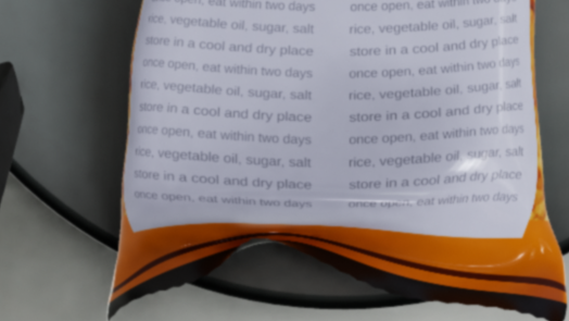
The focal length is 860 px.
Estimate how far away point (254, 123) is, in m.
0.17
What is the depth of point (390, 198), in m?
0.17
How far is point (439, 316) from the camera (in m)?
0.22
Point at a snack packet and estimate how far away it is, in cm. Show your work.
Location: (283, 61)
Edges: (136, 29), (534, 29)
Span in pixels = 534 − 136 = 398 px
Real span ≈ 8.3 cm
Depth = focal length × real span ÷ span in pixels = 860 × 8.3 ÷ 398 = 17.9 cm
